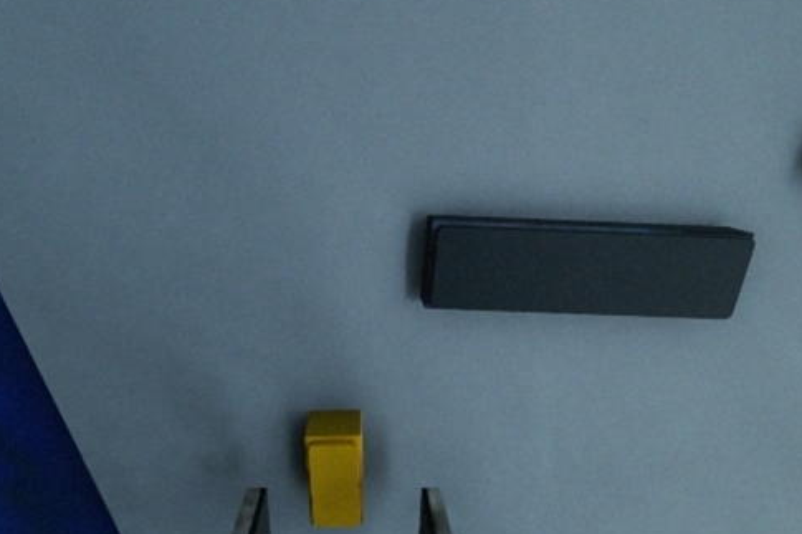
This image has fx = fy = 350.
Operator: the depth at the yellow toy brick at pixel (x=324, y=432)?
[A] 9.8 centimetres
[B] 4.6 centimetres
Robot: [A]
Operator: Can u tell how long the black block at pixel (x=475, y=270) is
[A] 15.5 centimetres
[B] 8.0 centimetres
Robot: [B]
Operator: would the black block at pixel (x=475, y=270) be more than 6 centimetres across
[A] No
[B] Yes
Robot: [A]
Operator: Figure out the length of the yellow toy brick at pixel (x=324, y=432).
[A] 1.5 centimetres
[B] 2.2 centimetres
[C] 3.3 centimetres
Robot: [C]
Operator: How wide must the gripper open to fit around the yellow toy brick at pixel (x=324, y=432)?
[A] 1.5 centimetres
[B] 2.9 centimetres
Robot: [A]
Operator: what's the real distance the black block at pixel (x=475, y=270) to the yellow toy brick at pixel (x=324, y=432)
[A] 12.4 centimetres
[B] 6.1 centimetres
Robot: [B]
